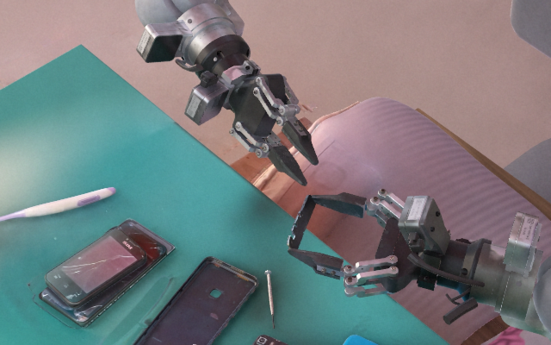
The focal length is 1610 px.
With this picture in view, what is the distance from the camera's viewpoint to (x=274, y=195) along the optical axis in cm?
239.7

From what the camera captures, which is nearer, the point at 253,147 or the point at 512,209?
the point at 253,147

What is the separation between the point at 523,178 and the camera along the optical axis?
2.764 meters

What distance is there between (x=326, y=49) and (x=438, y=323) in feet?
4.060

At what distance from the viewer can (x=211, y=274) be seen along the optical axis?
194.4cm

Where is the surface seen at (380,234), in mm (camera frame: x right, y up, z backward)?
(151, -89, -2327)

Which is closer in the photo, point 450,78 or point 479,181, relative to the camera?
point 479,181

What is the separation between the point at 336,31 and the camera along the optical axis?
3436 mm

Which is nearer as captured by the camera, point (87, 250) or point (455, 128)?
point (87, 250)

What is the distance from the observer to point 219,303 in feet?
6.280

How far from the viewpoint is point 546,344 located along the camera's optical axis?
222.4 cm

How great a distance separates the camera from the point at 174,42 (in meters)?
1.852

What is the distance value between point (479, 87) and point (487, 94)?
26mm

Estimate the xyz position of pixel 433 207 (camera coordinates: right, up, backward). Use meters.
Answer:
(0.159, -0.035, -1.620)

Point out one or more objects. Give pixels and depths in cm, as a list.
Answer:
- black back cover (195, 316): 190.1 cm
- small black cracked phone (126, 256): 193.2 cm

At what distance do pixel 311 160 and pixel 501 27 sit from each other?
175.8 centimetres

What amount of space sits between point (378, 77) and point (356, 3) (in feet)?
0.781

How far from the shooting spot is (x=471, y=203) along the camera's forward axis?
236.5 cm
